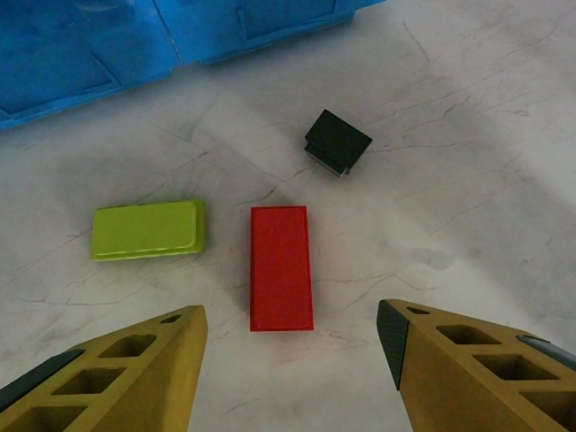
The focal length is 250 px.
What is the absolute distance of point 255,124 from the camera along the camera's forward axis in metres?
0.172

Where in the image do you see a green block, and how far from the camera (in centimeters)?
[161,239], 13.8 centimeters

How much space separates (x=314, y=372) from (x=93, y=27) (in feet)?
0.704

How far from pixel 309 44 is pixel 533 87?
16.8 cm

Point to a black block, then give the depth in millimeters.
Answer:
(339, 136), 134 millimeters

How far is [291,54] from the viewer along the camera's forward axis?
0.186 meters

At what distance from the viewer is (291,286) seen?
0.125 meters

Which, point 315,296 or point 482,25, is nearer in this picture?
point 315,296

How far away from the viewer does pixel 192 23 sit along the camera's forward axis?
0.436 ft

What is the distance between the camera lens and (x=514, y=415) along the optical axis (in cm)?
4.2

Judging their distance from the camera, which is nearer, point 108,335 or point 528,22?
point 108,335

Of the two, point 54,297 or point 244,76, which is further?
point 244,76

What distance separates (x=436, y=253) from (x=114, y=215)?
0.632 ft

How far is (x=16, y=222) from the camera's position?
15.1 centimetres

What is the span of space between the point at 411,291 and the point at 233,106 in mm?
169

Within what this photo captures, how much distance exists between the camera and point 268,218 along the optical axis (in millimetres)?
132

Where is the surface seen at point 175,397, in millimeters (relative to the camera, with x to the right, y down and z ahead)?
(-31, 49, 69)

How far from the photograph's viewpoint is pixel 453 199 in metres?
0.163

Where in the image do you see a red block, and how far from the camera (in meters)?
(275, 273), 0.126 meters

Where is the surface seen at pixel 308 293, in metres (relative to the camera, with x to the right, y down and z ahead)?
(0.010, 0.039, 0.129)
